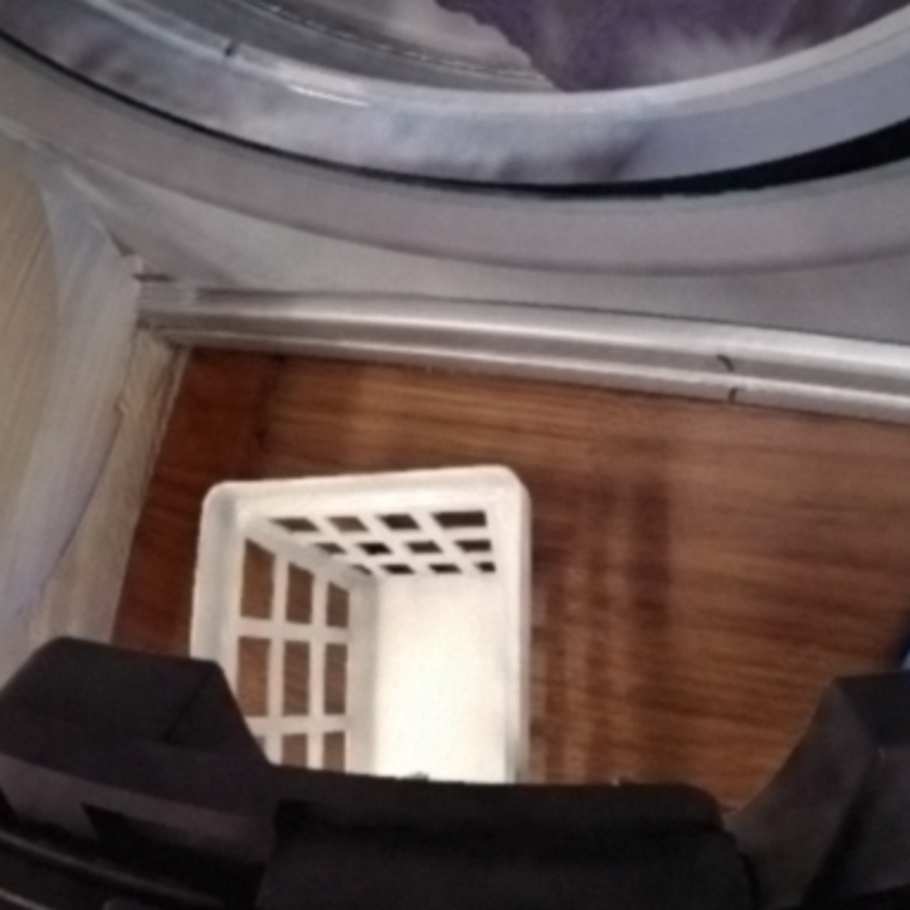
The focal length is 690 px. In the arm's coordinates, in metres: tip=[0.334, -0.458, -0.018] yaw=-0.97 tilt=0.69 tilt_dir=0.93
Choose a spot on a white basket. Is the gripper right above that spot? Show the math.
White basket: pixel (406, 670)
Where the gripper would land: (527, 786)
Offset right in the image ≈ -0.058 m
Offset up in the image ≈ 0.024 m
Image right, in the arm's axes = (cos(yaw), sin(yaw)) = (cos(-0.97), sin(-0.97)) = (0.565, -0.825)
Image up, in the arm's axes = (-sin(yaw), cos(yaw)) = (0.825, 0.565)
Move = offset right · image right + offset up · image up = -0.058 · (0.565, -0.825) + 0.024 · (0.825, 0.565) = (-0.013, 0.061) m
Goal = tip + move = (0.334, -0.458) + (-0.013, 0.061) = (0.321, -0.397) m
Distance to move = √((-0.013)² + 0.061²) = 0.062 m
Lined up (within 0.02 m)? 0.062 ≥ 0.02, so no
